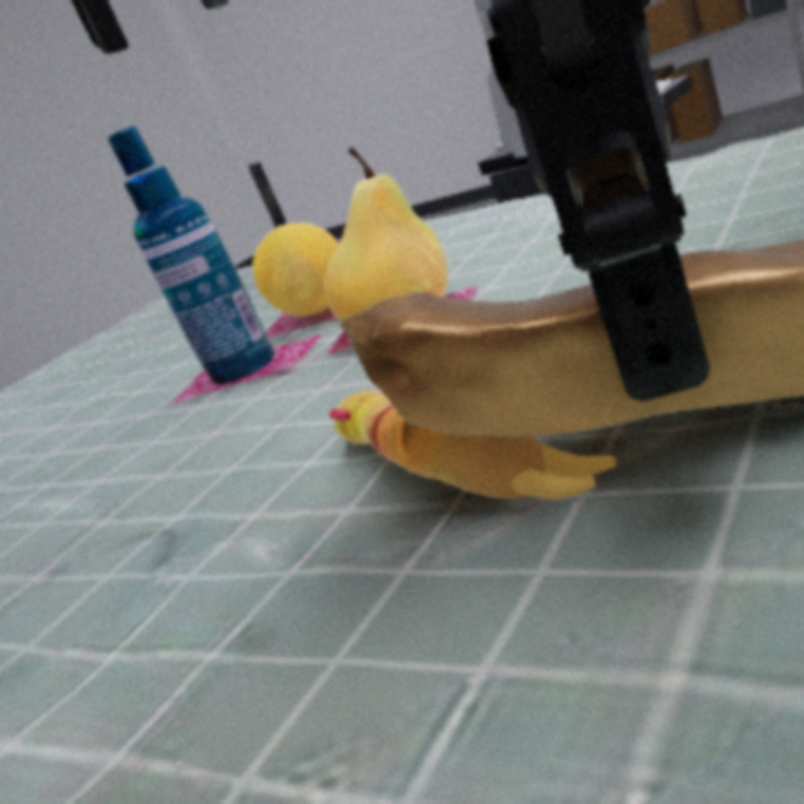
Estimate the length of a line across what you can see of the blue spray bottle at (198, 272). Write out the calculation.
True span ~ 4.4 cm
Edges: (161, 291), (229, 257)
Span in pixels = sqrt((229 - 161)**2 + (291 - 257)**2) = 76 px
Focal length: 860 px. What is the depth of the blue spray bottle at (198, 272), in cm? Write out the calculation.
Depth = focal length * true span / span in pixels = 860 * 4.4 / 76 = 49.8 cm
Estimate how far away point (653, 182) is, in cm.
17.5
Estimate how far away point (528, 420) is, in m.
0.26
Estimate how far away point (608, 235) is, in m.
0.18
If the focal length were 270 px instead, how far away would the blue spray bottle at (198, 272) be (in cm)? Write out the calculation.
Depth = focal length * true span / span in pixels = 270 * 4.4 / 76 = 15.6 cm
